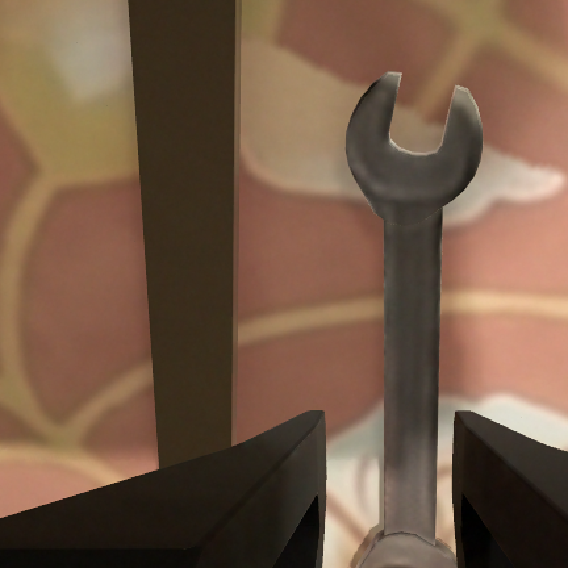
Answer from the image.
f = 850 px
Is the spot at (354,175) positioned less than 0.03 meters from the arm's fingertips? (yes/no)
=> No.
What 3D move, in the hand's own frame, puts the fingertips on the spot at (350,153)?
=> Left by 0.006 meters, up by 0.042 meters, forward by 0.020 meters.
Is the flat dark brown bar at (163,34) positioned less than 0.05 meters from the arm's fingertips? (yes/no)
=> No.
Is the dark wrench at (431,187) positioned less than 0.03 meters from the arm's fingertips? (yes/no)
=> No.
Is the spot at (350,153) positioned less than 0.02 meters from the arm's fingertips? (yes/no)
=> No.
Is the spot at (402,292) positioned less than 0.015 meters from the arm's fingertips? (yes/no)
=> No.
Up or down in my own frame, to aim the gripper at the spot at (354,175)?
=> Up.
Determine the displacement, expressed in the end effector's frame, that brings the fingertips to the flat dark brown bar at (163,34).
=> Left by 0.034 meters, up by 0.060 meters, forward by 0.019 meters.
